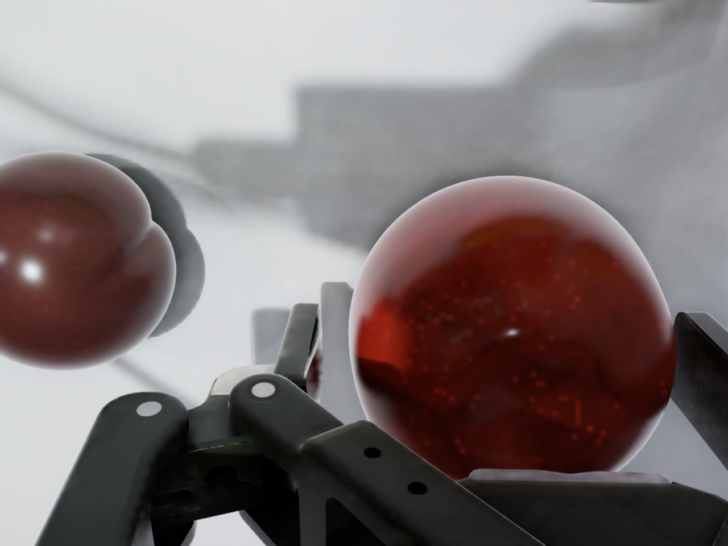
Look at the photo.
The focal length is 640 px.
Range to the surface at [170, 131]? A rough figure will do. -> 17 centimetres
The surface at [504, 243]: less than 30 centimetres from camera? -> yes
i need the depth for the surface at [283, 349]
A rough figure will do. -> 13 centimetres
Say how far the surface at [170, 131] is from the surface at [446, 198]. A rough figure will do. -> 8 centimetres
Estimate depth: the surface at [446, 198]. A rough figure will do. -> 14 centimetres
